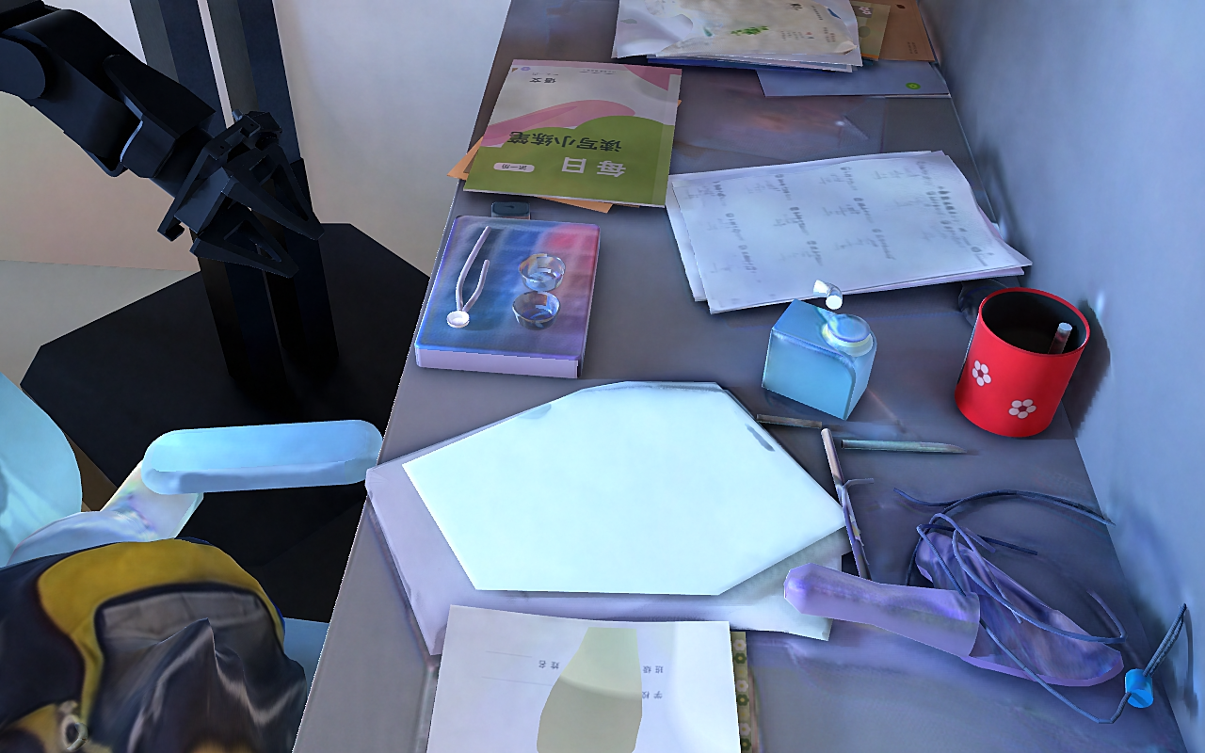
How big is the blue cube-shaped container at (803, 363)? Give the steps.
Real size ≈ 8.9 cm
Edges: (768, 345), (869, 373)
Apparent size = √((869 - 768)² + (373 - 345)²) = 105 px
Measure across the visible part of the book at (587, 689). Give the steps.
Real size ≈ 5.7 cm
Edges: (551, 689), (641, 689)
Apparent size = 641 - 551 = 90 px
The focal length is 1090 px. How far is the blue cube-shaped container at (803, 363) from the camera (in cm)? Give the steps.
Depth = focal length × real size / apparent size = 1090 × 8.9 / 105 = 92.4 cm
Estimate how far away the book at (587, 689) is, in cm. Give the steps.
Depth = focal length × real size / apparent size = 1090 × 5.7 / 90 = 69.0 cm
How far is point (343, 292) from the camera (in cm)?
181.7
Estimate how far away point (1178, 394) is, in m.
0.73
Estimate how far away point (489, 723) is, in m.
0.67
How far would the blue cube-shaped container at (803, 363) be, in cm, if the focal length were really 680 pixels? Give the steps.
Depth = focal length × real size / apparent size = 680 × 8.9 / 105 = 57.6 cm
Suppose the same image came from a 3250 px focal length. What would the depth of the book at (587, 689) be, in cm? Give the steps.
Depth = focal length × real size / apparent size = 3250 × 5.7 / 90 = 205.8 cm
